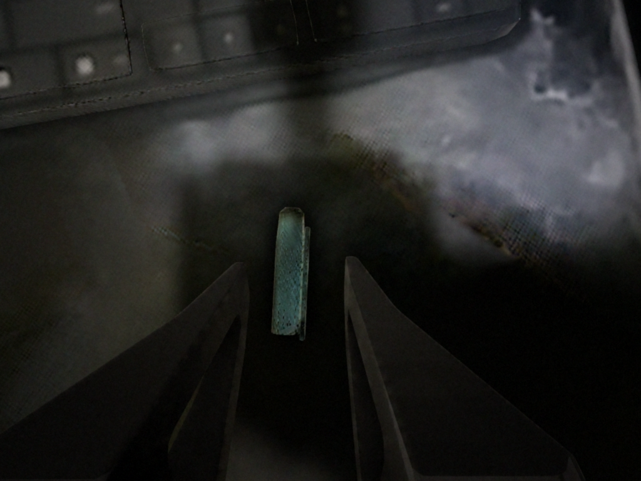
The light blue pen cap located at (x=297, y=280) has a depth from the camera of 16.0 cm.
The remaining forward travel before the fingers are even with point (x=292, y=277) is 2.8 cm.
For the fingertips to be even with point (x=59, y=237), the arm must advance 4.6 cm.
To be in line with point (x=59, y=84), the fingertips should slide 9.3 cm to the left.
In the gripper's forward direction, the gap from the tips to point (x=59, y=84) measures 7.4 cm.
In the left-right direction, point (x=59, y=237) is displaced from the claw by 10.0 cm to the left.
